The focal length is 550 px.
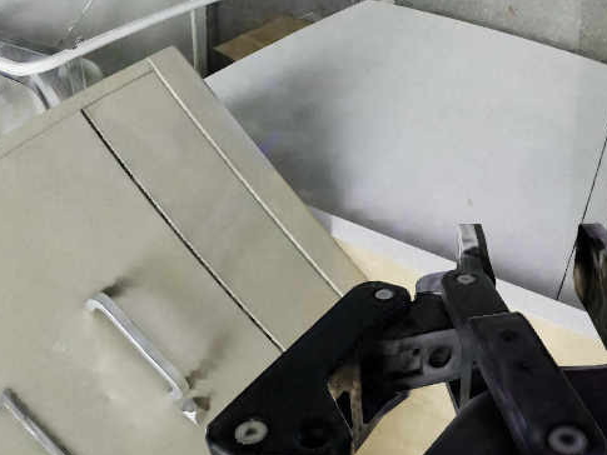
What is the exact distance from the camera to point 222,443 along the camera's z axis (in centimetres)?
8.0

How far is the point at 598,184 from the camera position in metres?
0.63

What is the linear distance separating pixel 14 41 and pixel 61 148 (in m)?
0.45

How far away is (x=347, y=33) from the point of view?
3.325ft

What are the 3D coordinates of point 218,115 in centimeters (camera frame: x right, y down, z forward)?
(-8.2, -10.3, 50.3)

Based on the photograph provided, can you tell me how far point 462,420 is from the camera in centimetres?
8.4

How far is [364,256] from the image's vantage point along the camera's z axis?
51.7cm

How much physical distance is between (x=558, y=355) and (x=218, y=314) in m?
0.30

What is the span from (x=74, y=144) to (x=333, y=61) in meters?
0.58

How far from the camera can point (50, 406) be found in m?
0.33

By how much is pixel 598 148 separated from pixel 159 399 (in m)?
0.66

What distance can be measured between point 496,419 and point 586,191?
2.055 feet

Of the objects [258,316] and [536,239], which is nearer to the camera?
[258,316]

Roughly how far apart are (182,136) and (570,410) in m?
0.44

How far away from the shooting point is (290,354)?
0.328ft

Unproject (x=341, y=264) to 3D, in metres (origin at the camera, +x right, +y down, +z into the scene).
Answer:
(0.035, 0.035, 0.518)

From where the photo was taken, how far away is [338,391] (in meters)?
0.10

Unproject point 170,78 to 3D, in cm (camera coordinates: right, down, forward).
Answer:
(-12.7, -13.5, 48.8)

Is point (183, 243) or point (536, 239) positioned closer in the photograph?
point (183, 243)

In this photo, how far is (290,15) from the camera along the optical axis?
148.4 centimetres
